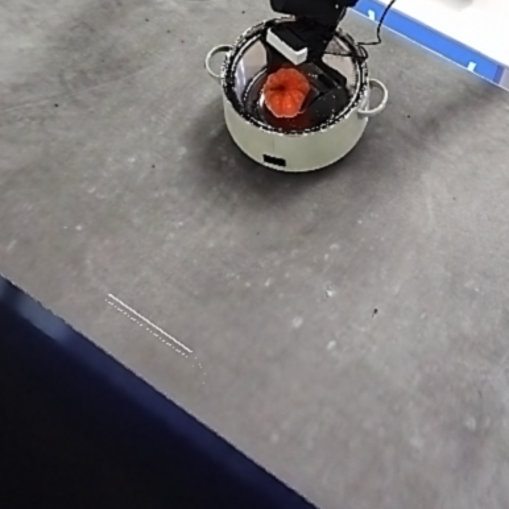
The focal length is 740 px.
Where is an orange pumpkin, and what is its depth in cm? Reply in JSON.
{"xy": [288, 82], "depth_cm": 120.5}
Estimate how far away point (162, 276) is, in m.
1.181
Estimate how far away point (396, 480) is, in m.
1.045
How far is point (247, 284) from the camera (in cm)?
117.8
